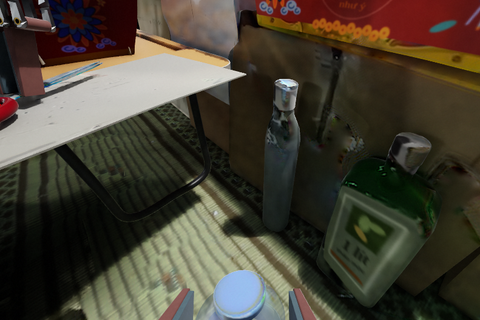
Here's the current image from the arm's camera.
Between point (174, 196) and the slender glass bottle near (277, 156), the end-of-arm tool is nearest to the slender glass bottle near (277, 156).
The green glass bottle near (371, 255) sits 8.4 in from the gripper's fingertips.
The fingertips will meet point (378, 163) after a gripper-frame move of 6.0 in to the right, 3.7 in up and 4.5 in forward.
